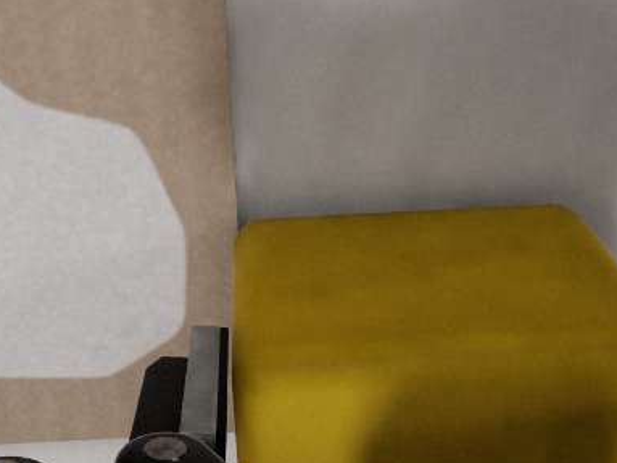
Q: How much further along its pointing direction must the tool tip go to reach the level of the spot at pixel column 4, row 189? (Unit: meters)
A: 0.025 meters
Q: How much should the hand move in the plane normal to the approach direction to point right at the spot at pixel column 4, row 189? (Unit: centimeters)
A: 8.0 centimeters to the left, then 2.7 centimeters up
